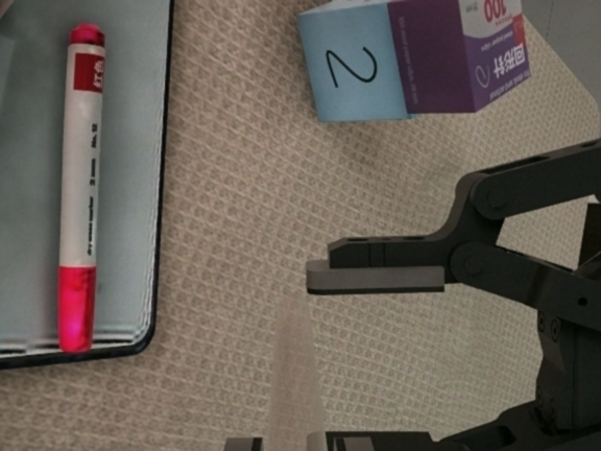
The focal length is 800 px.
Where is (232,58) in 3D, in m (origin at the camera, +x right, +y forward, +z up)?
(-0.038, 0.447, 0.093)

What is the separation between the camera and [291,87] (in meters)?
0.488

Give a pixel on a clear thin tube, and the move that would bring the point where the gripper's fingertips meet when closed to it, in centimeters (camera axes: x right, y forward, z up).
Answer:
(295, 411), offset (-0.1, 3.2, 0.9)

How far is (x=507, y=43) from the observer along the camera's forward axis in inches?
18.05

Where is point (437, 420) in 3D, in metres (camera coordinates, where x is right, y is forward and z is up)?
(0.112, 0.653, -0.159)

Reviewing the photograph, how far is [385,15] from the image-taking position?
448mm

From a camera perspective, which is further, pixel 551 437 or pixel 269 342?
pixel 269 342

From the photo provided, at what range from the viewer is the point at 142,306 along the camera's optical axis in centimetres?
40.0

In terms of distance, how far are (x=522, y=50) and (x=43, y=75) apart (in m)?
0.277

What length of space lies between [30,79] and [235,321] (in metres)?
0.184

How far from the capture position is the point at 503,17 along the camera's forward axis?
45.3 centimetres

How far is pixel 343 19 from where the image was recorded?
0.467m

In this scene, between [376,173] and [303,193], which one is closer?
[303,193]

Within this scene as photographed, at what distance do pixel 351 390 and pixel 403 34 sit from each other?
0.249 m

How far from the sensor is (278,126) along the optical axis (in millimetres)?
480

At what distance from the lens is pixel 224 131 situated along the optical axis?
0.446 m

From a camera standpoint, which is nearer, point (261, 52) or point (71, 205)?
point (71, 205)

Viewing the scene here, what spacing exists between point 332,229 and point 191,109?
0.145m
